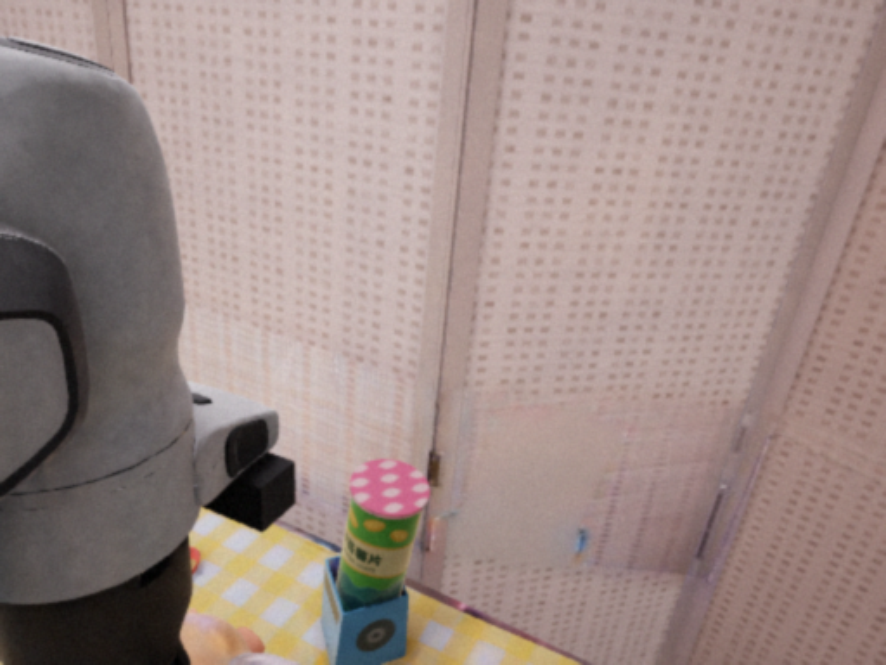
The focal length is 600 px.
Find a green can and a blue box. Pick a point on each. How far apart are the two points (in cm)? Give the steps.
Green can: pixel (385, 558), depth ≈ 53.4 cm
Blue box: pixel (386, 636), depth ≈ 59.0 cm
Difference across the image ≈ 9.7 cm
Depth difference = 59.0 - 53.4 = 5.6 cm
Total distance = √(difference across the image² + depth difference²) = √(9.7² + 5.6²) = 11.2 cm
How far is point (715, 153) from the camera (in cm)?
67.9
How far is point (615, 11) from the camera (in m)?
0.586
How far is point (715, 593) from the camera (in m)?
0.992
